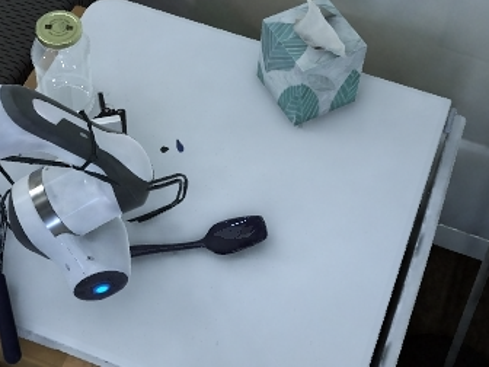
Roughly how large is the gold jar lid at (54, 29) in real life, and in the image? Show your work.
Physical size ≈ 6.6 cm
Edge pixels: (35, 29), (82, 29)
Size in the image = 82 - 35 = 47 px
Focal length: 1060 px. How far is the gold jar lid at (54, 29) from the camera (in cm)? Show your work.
Distance = focal length × physical size / size in the image = 1060 × 6.6 / 47 = 148.9 cm
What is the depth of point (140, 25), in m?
1.738
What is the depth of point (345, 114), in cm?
162.5
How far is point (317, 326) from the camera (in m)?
1.401
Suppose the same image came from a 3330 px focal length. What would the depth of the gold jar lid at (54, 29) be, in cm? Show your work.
Distance = focal length × physical size / size in the image = 3330 × 6.6 / 47 = 467.6 cm
